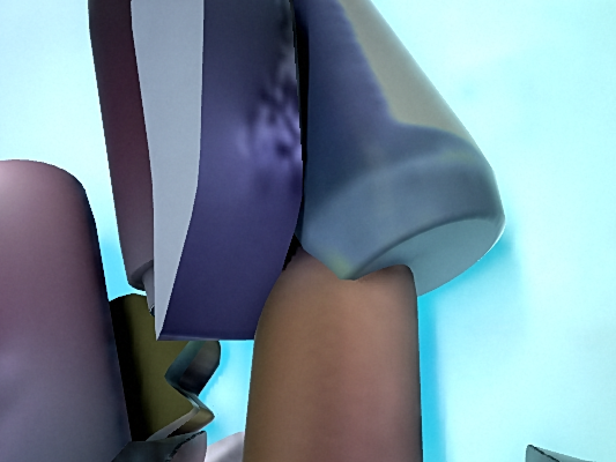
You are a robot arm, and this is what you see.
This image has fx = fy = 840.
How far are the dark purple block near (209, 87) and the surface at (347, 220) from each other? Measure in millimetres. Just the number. 49
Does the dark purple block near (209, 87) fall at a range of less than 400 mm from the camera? Yep
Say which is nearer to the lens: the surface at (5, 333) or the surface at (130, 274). surface at (5, 333)
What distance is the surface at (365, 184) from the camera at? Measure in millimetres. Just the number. 215
